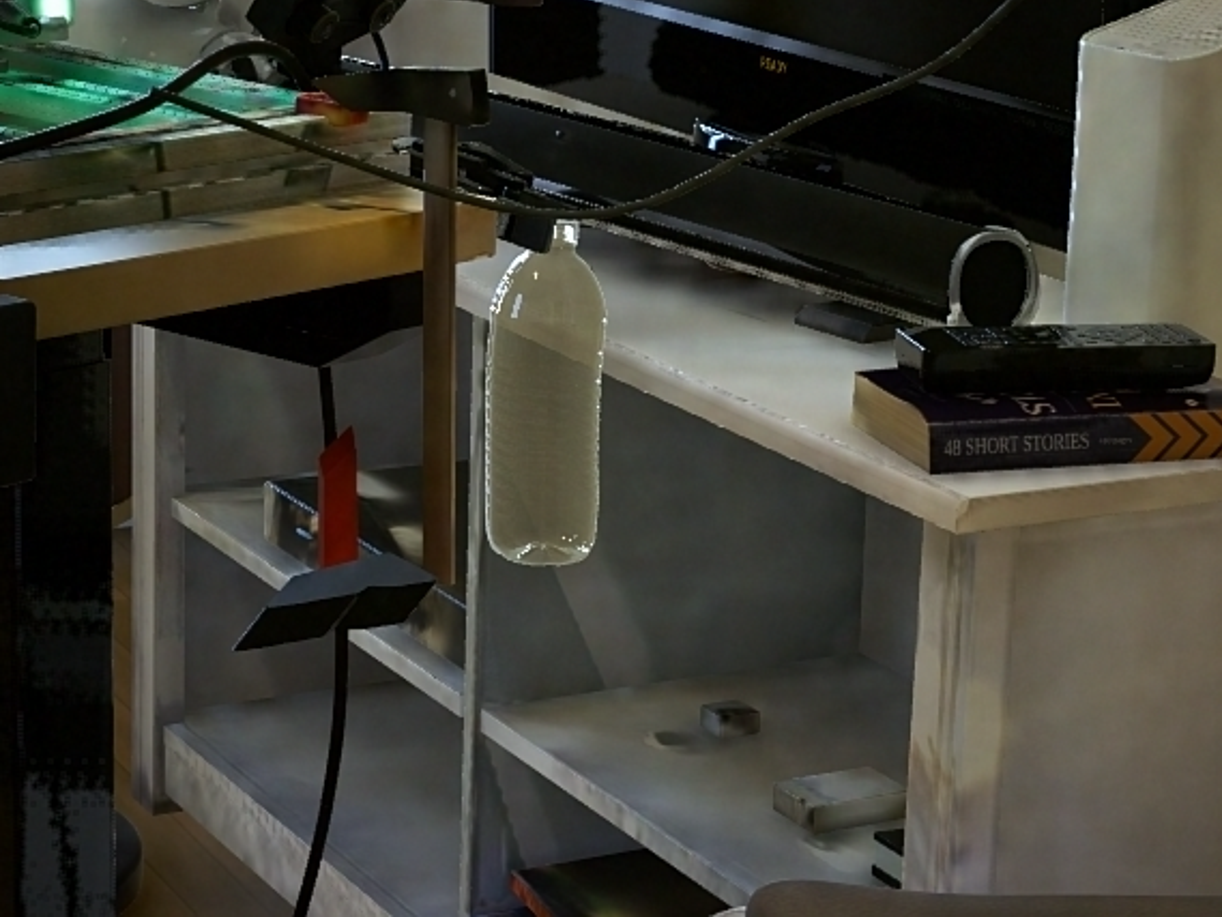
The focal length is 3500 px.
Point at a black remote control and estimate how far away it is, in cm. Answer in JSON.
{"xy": [941, 351], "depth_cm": 177.3}
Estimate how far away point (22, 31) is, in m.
1.697
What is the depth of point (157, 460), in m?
2.738
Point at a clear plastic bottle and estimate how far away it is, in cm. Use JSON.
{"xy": [565, 376], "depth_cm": 191.5}
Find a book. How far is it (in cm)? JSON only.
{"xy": [926, 432], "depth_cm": 174.7}
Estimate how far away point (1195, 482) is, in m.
1.779
